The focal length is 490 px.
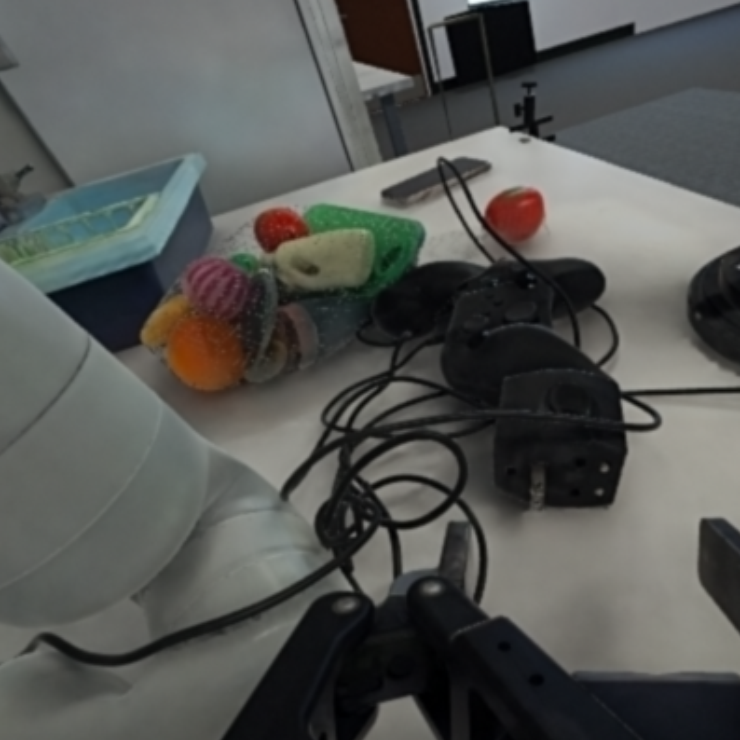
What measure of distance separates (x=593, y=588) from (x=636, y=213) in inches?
15.89

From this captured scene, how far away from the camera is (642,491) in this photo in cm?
21.9

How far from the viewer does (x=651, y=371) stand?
0.279m

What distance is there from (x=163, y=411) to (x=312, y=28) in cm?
87.7

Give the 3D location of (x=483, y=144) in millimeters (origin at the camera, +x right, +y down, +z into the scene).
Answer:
(215, -382, 819)

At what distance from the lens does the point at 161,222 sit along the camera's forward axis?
0.522 meters

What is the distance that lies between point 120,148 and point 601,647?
0.944 meters

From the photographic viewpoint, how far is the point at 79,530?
0.136 m

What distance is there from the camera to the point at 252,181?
3.078 ft

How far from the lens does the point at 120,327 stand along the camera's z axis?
0.548 metres

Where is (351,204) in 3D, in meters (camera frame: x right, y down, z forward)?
(-0.005, -0.244, 0.754)

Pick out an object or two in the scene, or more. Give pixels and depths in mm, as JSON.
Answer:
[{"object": "red tomato toy", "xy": [522, 217], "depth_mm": 444}]

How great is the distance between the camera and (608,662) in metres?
0.171

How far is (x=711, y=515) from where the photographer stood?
196 millimetres
